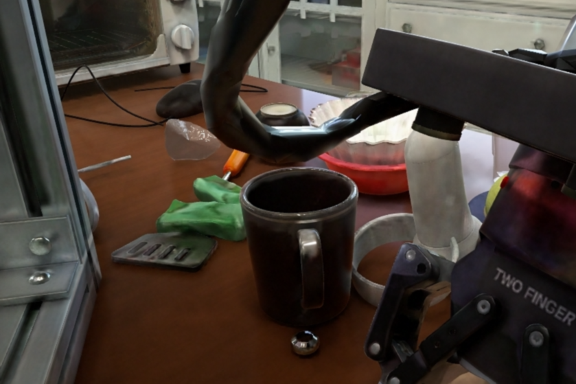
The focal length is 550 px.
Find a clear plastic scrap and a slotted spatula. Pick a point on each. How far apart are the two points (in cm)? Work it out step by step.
Clear plastic scrap: pixel (176, 131), depth ≈ 58.0 cm
Slotted spatula: pixel (198, 242), depth ≈ 45.3 cm
Gap across the image ≈ 11.8 cm
Depth gap = 58.0 - 45.3 = 12.7 cm
Straight-line distance = √(gap across the image² + depth gap²) = √(11.8² + 12.7²) = 17.3 cm
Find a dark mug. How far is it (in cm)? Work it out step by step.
Pixel: (277, 205)
Edge pixels: (298, 166), (298, 325)
Apparent size = 325 - 166 = 159 px
True size ≈ 10.8 cm
Depth = focal length · true size / apparent size = 550 · 10.8 / 159 = 37.4 cm
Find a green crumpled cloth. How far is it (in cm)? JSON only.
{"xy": [223, 225], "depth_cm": 46.0}
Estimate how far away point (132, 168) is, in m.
0.597
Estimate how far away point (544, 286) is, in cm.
22.5
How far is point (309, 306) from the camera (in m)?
0.323
